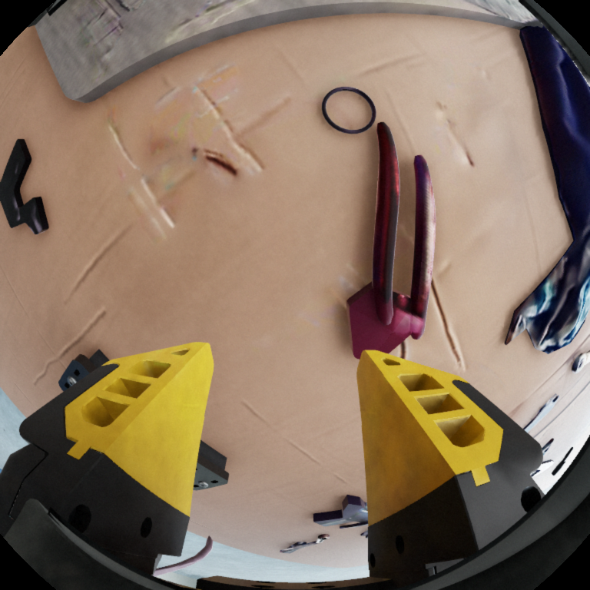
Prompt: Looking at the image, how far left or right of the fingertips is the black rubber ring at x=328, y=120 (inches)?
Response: In the left-right direction, the black rubber ring at x=328, y=120 is displaced from the claw by 0.9 inches right.

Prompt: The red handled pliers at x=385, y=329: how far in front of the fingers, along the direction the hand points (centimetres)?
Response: Measured along the approach axis, the fingertips are short of the red handled pliers at x=385, y=329 by 6.7 centimetres.

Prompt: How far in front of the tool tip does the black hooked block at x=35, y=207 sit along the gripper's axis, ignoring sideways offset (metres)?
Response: Depth-wise, along the approach, the black hooked block at x=35, y=207 lies in front of the fingers by 0.082 metres.

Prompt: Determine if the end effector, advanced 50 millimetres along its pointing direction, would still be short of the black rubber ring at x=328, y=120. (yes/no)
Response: yes

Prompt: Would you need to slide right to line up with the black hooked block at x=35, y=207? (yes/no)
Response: no

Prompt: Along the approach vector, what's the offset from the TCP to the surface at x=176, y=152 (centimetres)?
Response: Only counting the approach direction, the surface at x=176, y=152 is forward of the fingertip plane by 9.7 centimetres.

